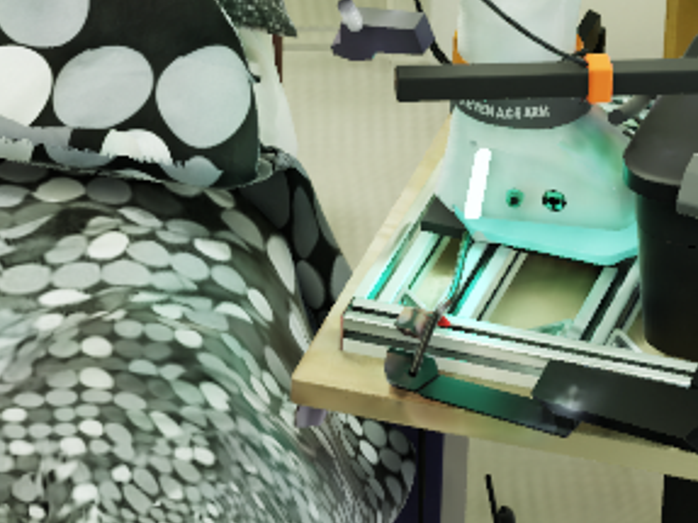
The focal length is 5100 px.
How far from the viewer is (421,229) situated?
482.0 cm

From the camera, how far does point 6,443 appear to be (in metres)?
4.52

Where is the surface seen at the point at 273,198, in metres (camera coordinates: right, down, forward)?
(-0.073, -0.062, 4.969)

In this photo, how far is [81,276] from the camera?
15.675 ft

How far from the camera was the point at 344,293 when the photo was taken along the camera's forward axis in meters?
4.80

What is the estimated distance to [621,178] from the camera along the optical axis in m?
4.78

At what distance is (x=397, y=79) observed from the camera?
424.0 cm

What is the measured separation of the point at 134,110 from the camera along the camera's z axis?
15.992 feet

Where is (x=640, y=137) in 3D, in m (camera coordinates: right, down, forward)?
(0.266, -0.113, 4.658)

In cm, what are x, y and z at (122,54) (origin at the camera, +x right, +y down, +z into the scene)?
(-21.7, -19.9, 490.0)

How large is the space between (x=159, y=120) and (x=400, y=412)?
1.359 ft

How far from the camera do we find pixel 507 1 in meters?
4.71

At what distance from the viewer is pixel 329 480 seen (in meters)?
4.71
